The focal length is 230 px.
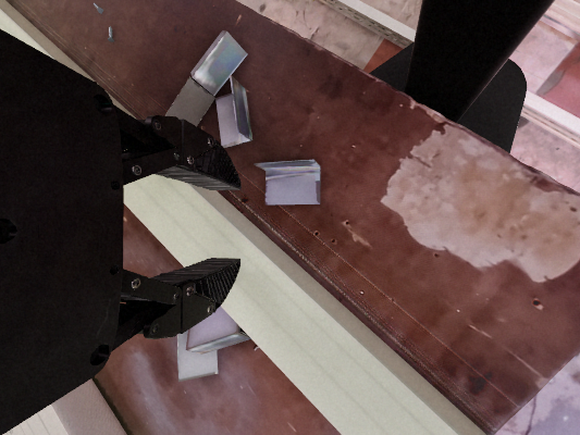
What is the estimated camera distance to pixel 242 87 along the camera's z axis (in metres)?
0.249

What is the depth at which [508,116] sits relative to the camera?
0.586 metres

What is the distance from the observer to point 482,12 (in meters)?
0.272

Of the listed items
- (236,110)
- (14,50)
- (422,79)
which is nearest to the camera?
(14,50)

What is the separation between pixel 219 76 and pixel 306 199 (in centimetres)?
16.4

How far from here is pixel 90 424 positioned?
0.289 m

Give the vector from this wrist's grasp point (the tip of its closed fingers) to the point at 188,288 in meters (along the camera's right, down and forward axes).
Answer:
(-0.002, 0.032, -0.070)

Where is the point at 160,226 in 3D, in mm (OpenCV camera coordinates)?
(-123, 9, 241)

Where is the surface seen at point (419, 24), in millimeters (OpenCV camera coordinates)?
(209, -308, 354)

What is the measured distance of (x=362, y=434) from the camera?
0.167 meters

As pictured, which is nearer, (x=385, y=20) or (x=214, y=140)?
(x=214, y=140)

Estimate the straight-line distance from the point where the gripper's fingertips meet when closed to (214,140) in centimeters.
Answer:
6.9

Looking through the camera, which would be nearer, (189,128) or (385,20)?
(189,128)

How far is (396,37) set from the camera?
89.8 cm

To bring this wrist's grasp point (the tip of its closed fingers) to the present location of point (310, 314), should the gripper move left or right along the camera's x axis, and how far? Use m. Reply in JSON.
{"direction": "right", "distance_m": 0.067}

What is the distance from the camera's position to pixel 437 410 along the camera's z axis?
0.509ft

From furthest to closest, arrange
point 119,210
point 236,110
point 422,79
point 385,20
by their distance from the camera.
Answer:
point 385,20
point 422,79
point 236,110
point 119,210

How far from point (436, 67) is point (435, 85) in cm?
4.9

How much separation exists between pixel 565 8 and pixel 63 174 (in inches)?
51.70

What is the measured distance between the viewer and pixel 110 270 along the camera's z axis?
7.5 centimetres

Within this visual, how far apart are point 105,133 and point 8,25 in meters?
0.463

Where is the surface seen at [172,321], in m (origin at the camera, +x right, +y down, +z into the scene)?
(-0.054, 0.049, 0.116)

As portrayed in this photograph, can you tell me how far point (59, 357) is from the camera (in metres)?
0.060

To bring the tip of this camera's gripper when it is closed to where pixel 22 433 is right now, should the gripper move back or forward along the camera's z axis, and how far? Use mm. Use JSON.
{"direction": "forward", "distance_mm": 108}

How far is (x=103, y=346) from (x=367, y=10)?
4.181 ft

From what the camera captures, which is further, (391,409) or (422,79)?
(422,79)

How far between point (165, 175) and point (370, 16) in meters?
1.171
